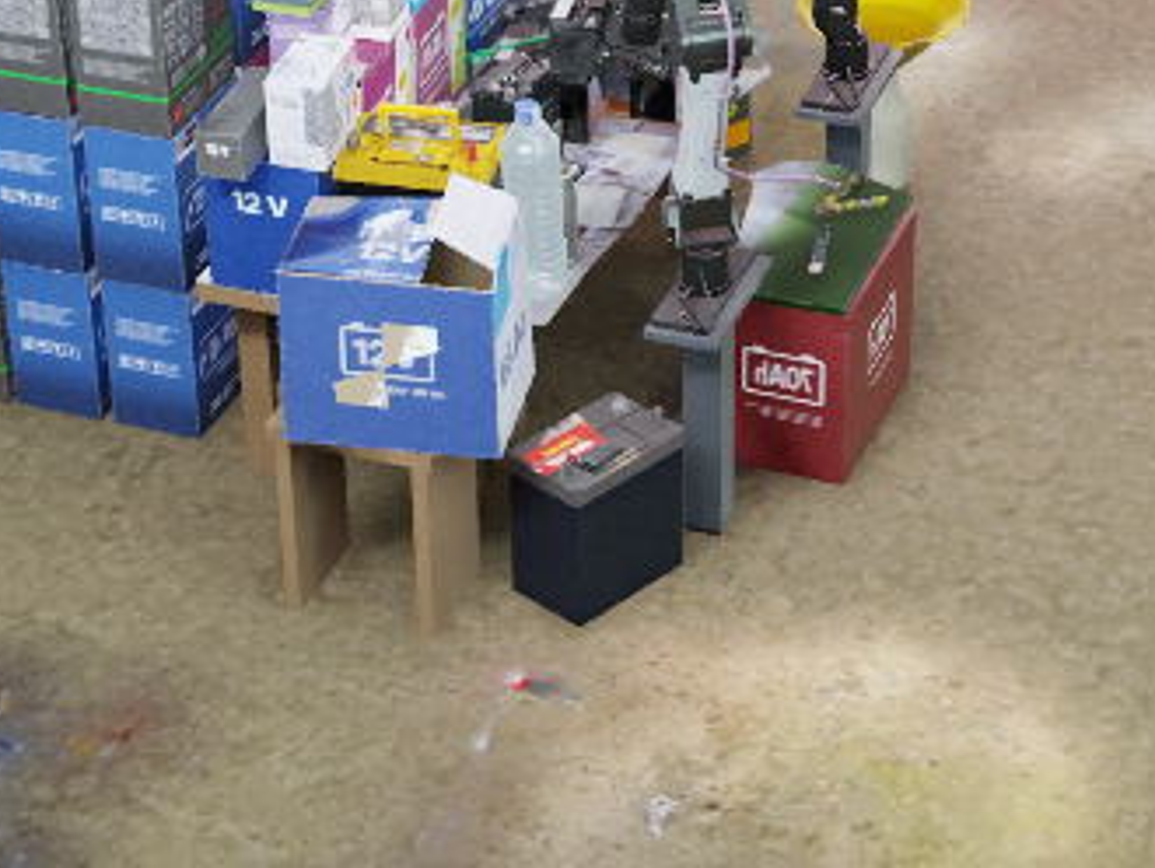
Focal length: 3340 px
Measure the width of the large blue carton at [418, 309] from the image.
1.1 ft.
Looking at the car battery at [596, 467], how wide is it?
0.7 ft.
Range to the large blue carton at [418, 309]?
13.1 ft.
Let me check the distance from the car battery at [596, 467] to the red carton at [782, 404].
1.3 ft.
